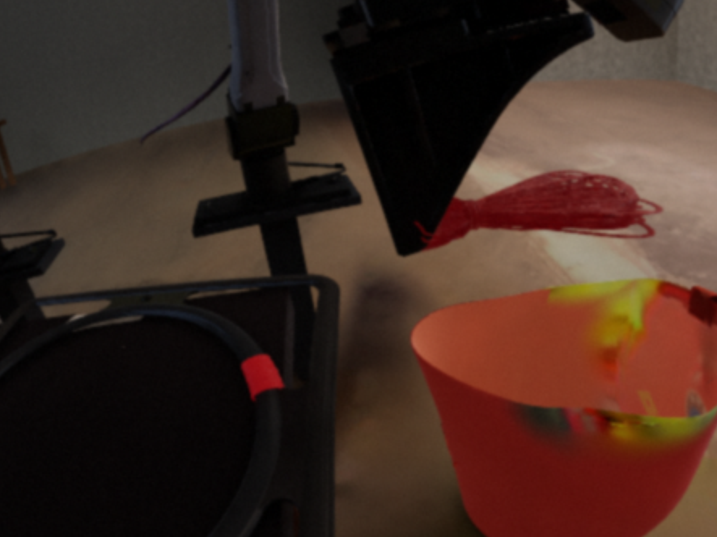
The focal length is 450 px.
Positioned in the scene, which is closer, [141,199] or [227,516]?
[227,516]

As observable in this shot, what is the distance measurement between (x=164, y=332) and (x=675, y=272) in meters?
1.094

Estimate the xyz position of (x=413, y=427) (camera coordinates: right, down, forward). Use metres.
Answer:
(0.080, 0.236, 0.633)

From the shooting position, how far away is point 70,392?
257 mm

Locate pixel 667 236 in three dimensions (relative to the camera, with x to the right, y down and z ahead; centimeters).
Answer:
(86.8, -8.4, 105.2)

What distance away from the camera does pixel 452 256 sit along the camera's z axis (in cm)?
105.6

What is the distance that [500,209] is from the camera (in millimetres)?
199

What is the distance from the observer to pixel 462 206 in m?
0.201

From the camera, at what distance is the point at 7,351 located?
0.300 m

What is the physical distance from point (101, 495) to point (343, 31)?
0.796ft

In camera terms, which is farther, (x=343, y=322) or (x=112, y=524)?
(x=343, y=322)

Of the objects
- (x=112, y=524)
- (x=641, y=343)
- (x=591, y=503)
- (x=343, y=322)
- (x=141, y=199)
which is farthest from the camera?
(x=141, y=199)

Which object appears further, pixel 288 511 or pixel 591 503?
pixel 591 503

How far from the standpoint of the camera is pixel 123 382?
264 millimetres

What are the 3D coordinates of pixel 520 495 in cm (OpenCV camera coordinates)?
(13.6, 19.5, 33.2)

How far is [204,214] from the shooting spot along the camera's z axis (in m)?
0.562

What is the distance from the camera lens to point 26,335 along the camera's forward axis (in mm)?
319

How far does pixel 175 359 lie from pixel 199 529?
132mm

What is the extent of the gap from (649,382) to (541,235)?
749 mm

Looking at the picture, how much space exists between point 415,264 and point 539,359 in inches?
22.50

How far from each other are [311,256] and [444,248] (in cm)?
33.3

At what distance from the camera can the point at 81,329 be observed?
323 millimetres

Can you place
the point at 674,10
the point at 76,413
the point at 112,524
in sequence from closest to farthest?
1. the point at 674,10
2. the point at 112,524
3. the point at 76,413
